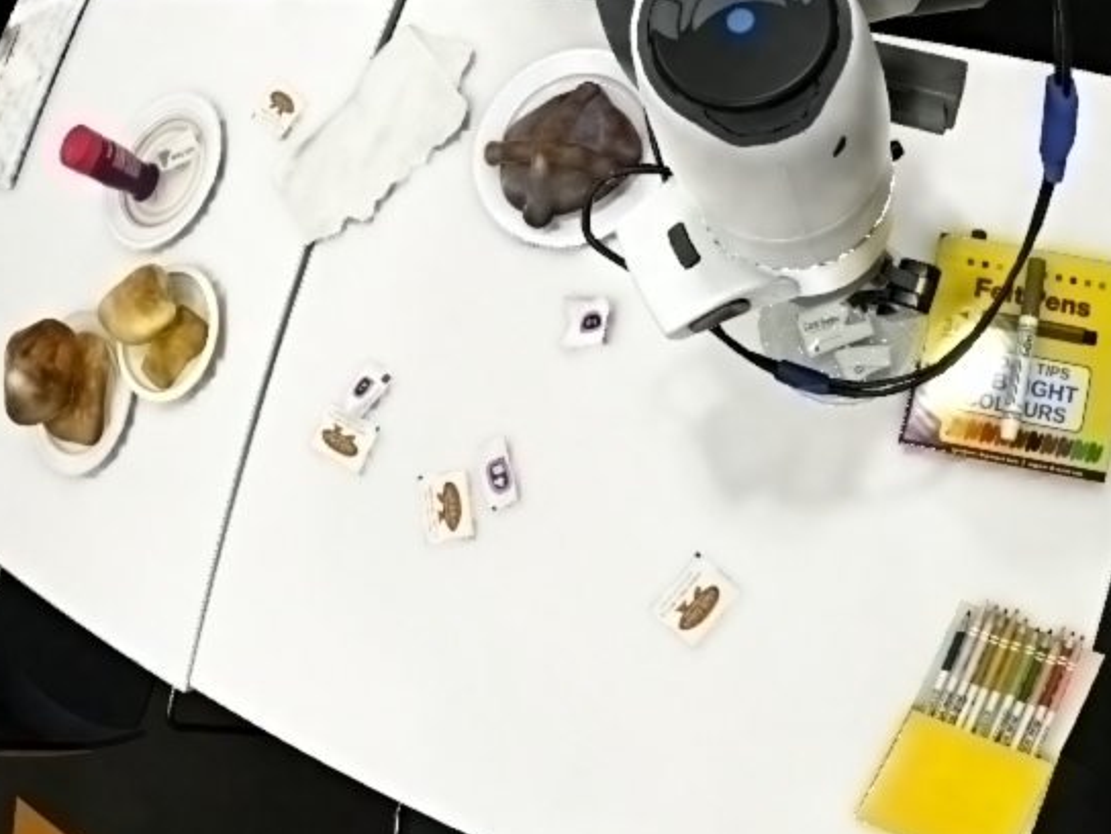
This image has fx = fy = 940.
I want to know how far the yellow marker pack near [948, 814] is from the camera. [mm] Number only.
586
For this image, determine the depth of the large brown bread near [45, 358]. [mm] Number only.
859
